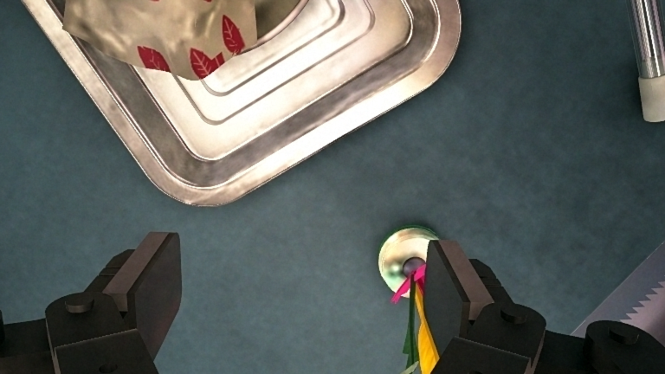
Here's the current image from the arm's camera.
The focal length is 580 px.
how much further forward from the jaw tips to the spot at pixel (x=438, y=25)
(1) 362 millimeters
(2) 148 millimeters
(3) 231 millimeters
2
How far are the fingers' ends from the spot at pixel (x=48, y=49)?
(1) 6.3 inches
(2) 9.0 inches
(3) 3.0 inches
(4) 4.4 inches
2
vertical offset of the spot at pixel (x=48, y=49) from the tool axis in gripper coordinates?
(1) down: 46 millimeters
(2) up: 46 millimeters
2
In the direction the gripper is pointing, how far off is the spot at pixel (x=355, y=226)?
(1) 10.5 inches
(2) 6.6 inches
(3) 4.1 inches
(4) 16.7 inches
2
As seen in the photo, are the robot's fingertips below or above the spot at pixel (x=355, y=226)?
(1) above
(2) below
2
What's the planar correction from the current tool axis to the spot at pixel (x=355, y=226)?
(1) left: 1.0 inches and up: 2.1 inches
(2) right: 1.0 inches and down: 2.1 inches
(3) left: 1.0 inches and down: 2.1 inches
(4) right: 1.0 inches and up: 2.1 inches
2
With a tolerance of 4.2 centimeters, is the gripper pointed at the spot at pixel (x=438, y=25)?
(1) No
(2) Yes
1
